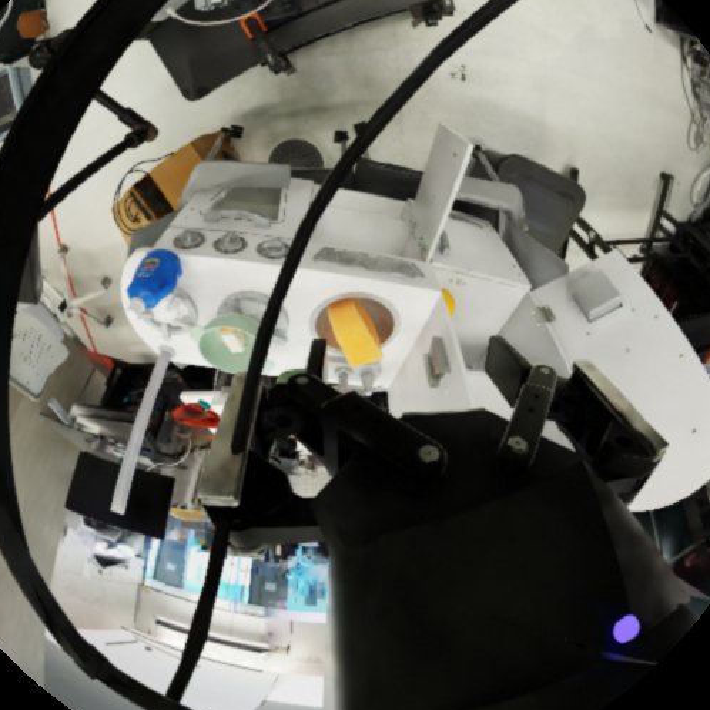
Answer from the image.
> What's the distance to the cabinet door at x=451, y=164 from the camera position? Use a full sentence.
The z-distance from the camera to the cabinet door at x=451, y=164 is 46.2 centimetres.
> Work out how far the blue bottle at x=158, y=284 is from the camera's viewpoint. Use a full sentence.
The distance between the lens and the blue bottle at x=158, y=284 is 38.2 centimetres.
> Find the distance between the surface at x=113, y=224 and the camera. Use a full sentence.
From the lens, the surface at x=113, y=224 is about 121.5 centimetres away.
